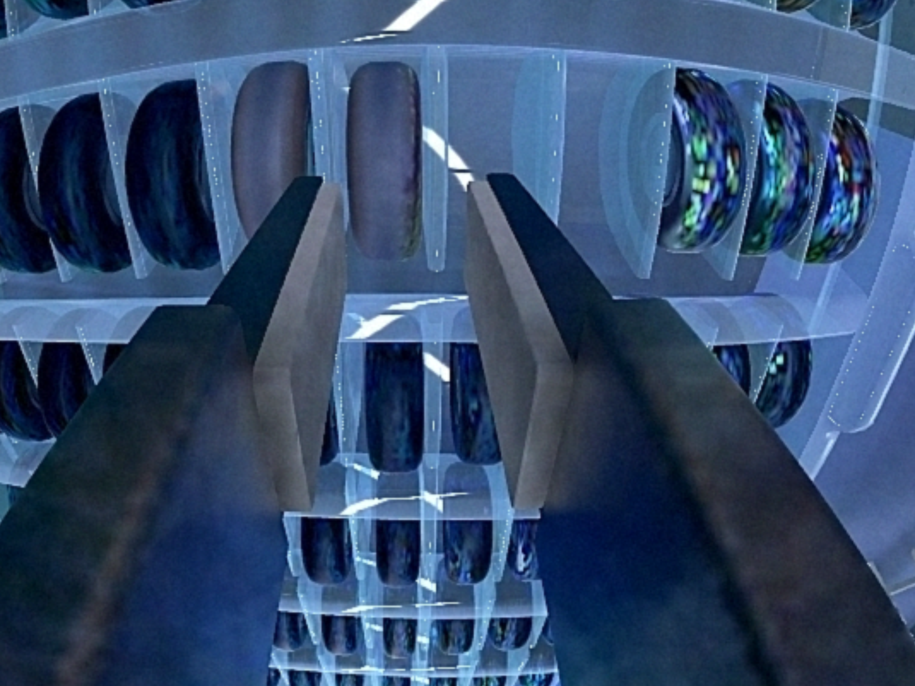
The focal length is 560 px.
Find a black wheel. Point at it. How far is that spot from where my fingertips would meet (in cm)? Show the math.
Where the fingertips would meet: pixel (405, 231), depth ≈ 8.8 cm
Black wheel: pixel (395, 214), depth ≈ 10.3 cm
Ahead = object depth − fingertip depth = 10.3 − 8.8 = 1.5 cm
Right of the fingertips ≈ -0.1 cm
Down from the fingertips ≈ -0.4 cm
Total distance = √(ahead² + right² + down²) = √(1.5² + (-0.1)² + (-0.4)²) = 1.6 cm
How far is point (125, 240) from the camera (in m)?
0.123
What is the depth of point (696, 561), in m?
0.020
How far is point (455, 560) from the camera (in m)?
0.157
